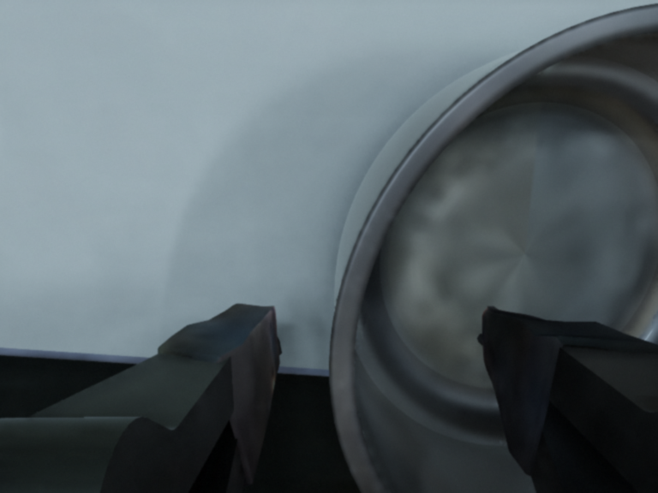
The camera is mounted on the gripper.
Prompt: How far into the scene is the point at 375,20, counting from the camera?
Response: 16.2 cm

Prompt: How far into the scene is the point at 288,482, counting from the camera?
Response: 20.4 cm

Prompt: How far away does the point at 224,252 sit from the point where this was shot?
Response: 17.2 cm

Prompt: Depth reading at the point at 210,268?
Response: 17.2 cm

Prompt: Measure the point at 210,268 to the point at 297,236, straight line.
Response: 2.2 cm

